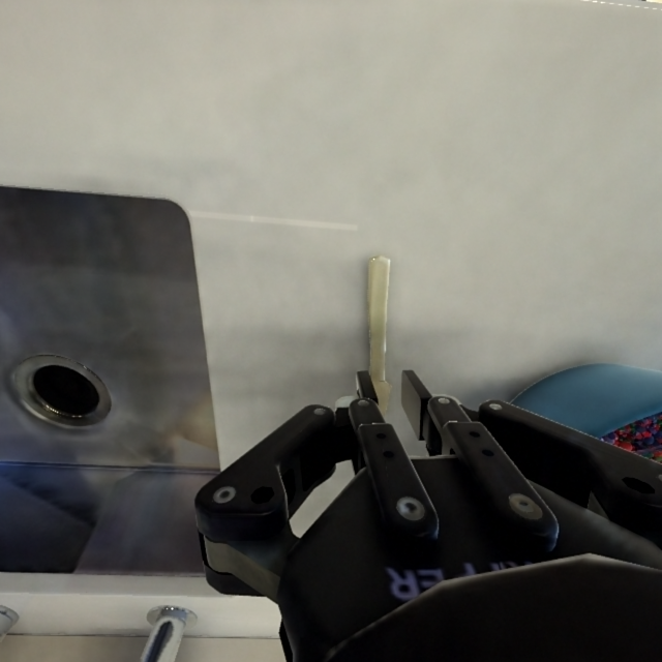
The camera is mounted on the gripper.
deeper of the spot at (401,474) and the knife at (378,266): the knife at (378,266)
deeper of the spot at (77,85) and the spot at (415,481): the spot at (77,85)
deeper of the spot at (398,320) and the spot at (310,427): the spot at (398,320)
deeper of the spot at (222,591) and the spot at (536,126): the spot at (536,126)
